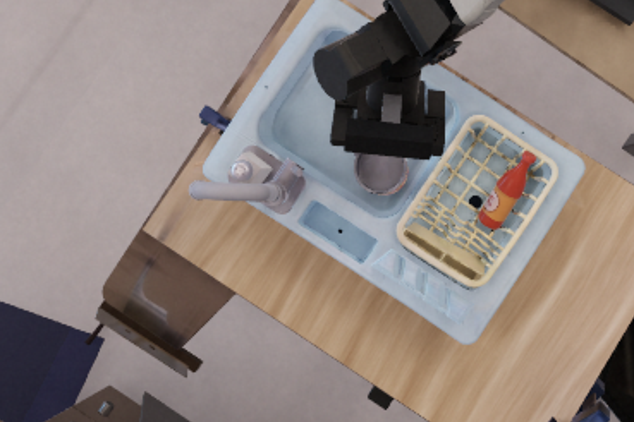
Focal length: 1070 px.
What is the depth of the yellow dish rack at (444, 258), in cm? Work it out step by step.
True size: about 18.4 cm
Edges: (434, 265), (519, 139)
Size in the image = sqrt((519 - 434)^2 + (265 - 139)^2) = 152 px
Depth = focal length * true size / size in the image = 1070 * 18.4 / 152 = 129.5 cm
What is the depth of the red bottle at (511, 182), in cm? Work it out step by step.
True size: about 10.8 cm
Edges: (487, 226), (529, 152)
Size in the image = sqrt((529 - 487)^2 + (226 - 152)^2) = 85 px
Depth = focal length * true size / size in the image = 1070 * 10.8 / 85 = 136.0 cm
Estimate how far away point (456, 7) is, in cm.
103.7
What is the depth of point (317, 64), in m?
1.097
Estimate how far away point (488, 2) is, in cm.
103.1
